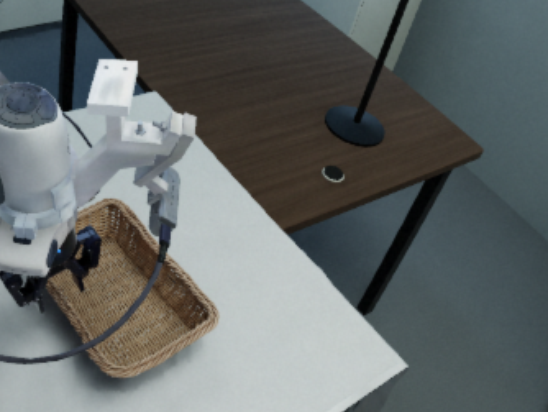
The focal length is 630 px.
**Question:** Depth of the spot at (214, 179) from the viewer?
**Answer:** 3.9 ft.

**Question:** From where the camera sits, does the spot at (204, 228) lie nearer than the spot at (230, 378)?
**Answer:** No.

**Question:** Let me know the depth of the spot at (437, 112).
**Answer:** 5.4 ft.

